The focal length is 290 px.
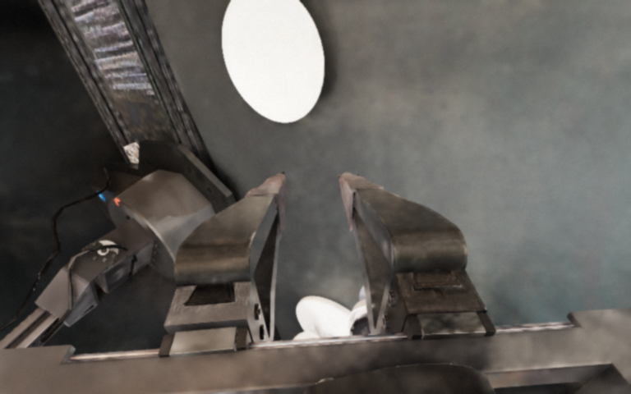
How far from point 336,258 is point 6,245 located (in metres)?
0.48

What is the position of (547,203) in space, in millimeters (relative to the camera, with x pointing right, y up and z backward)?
(150, -5, -187)

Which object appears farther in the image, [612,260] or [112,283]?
[112,283]

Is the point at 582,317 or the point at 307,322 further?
the point at 307,322

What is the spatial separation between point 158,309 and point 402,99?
61.0 cm

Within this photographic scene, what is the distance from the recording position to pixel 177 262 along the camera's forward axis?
7.4 cm

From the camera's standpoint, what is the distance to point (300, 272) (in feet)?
1.29

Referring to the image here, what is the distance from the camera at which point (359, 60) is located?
203mm

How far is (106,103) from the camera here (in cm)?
41.9

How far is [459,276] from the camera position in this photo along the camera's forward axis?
2.97 inches

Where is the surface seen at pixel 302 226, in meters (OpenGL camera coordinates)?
(-0.015, -0.034, -0.337)

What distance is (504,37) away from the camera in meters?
0.16

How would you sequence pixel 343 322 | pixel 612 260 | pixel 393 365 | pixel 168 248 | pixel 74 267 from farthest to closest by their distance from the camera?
pixel 343 322 > pixel 168 248 > pixel 74 267 > pixel 612 260 > pixel 393 365

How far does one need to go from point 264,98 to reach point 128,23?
168 mm

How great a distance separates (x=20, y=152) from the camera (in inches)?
15.81

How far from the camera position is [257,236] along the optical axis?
0.09m

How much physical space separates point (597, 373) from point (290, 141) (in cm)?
24.9
